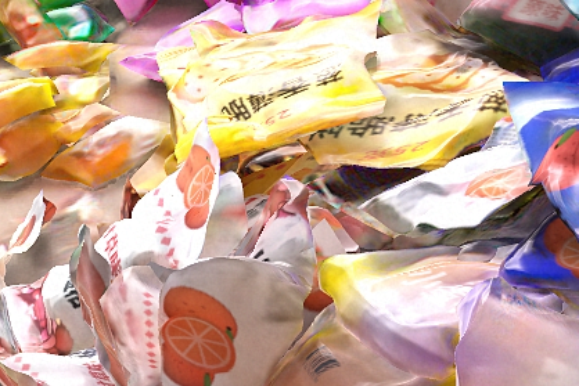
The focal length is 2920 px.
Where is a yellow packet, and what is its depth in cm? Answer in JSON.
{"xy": [301, 83], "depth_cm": 152.3}
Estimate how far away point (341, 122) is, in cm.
148.0
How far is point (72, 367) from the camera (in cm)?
133.7
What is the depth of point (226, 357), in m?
1.332
